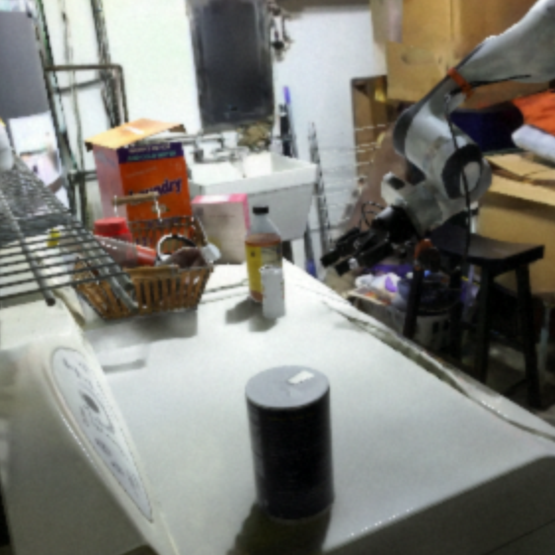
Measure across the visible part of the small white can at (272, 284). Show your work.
True size ≈ 9.6 cm
Opposite edges: (270, 265), (276, 317)
Size in the image = √((276 - 270)² + (317 - 265)²) = 52 px
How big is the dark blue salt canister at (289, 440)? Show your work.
True size ≈ 16.0 cm
Opposite edges: (285, 365), (295, 525)
Size in the image = √((295 - 285)² + (525 - 365)²) = 160 px
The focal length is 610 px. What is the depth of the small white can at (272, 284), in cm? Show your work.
Distance = focal length · true size / size in the image = 610 · 9.6 / 52 = 112.6 cm
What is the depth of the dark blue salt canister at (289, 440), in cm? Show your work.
Distance = focal length · true size / size in the image = 610 · 16.0 / 160 = 61.0 cm
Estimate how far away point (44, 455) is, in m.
0.538
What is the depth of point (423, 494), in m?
0.647
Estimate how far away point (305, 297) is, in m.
1.195
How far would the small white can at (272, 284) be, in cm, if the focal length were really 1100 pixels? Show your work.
Distance = focal length · true size / size in the image = 1100 · 9.6 / 52 = 203.1 cm
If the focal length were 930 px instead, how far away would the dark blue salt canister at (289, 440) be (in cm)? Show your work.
Distance = focal length · true size / size in the image = 930 · 16.0 / 160 = 93.0 cm
